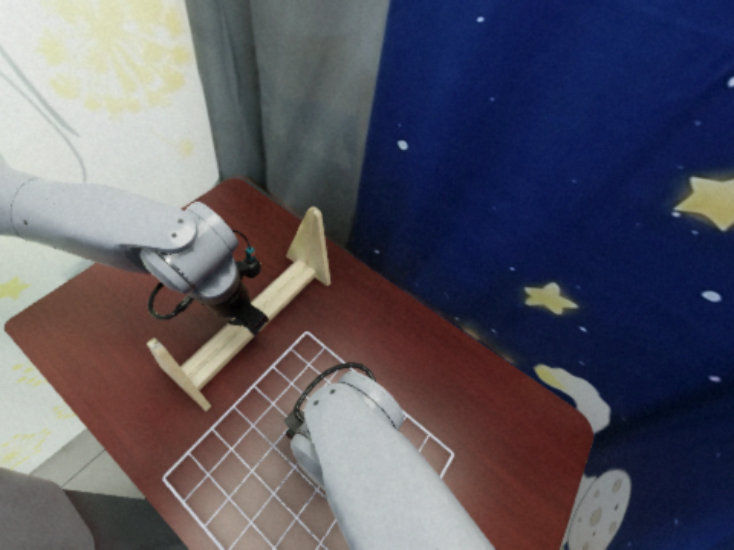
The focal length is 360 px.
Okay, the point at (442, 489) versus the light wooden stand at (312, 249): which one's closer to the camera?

point at (442, 489)

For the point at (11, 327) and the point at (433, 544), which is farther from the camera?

point at (11, 327)

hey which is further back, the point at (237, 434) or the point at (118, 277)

point at (118, 277)

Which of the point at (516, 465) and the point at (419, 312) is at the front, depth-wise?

point at (516, 465)

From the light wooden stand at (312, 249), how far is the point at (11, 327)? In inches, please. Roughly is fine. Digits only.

24

